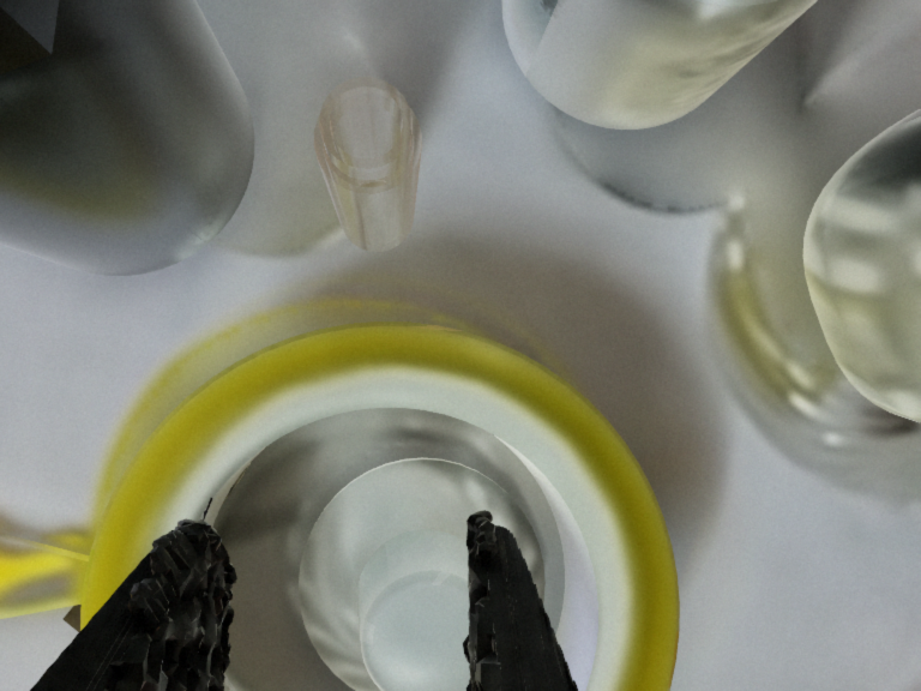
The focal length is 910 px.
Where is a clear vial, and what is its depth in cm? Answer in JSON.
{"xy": [351, 140], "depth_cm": 16.8}
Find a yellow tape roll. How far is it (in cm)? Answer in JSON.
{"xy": [308, 384], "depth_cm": 17.5}
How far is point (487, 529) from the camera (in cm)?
9.5
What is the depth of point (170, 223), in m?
0.175
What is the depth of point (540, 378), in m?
0.179
